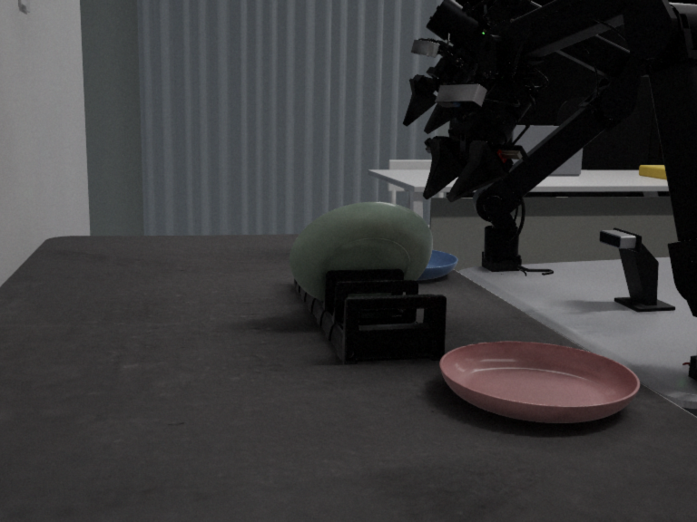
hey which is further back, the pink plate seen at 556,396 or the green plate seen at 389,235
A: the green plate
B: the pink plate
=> A
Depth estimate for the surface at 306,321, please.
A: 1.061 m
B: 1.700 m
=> A
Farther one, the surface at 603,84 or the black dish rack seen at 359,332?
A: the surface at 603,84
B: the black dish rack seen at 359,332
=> A
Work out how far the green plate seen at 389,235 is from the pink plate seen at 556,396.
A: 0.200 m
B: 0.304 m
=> B
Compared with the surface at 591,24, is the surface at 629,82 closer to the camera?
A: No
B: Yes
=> A
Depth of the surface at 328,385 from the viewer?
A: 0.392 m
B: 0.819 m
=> B
